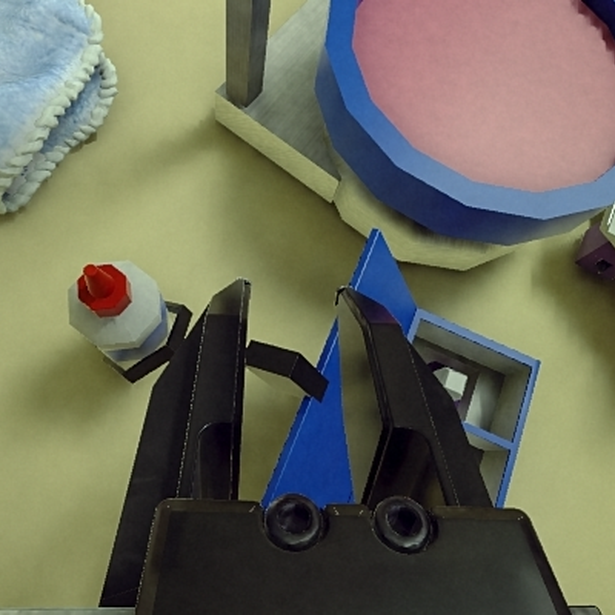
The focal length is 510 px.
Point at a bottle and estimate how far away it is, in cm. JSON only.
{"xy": [126, 292], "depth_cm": 17.2}
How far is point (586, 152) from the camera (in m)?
0.22
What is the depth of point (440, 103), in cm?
22.3
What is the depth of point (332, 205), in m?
0.28
